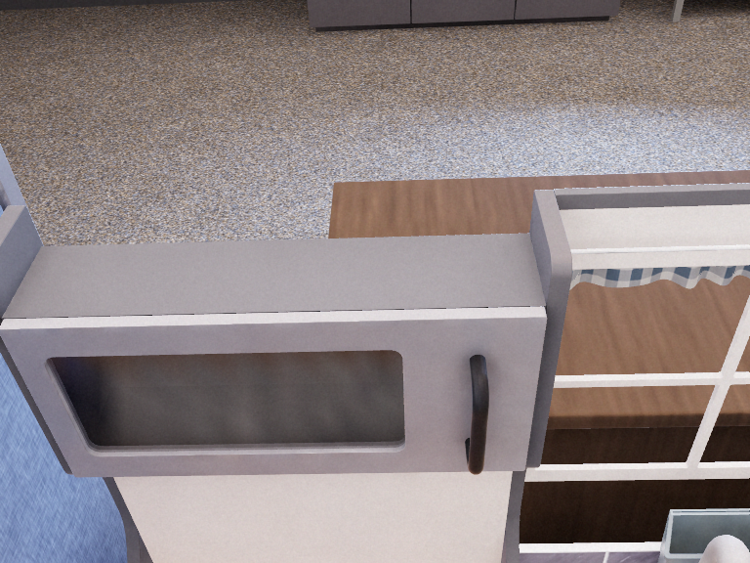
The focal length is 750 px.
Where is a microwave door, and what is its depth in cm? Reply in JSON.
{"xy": [235, 420], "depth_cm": 50.1}
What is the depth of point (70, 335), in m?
0.45
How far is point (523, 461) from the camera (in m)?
0.52
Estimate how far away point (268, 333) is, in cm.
44.2
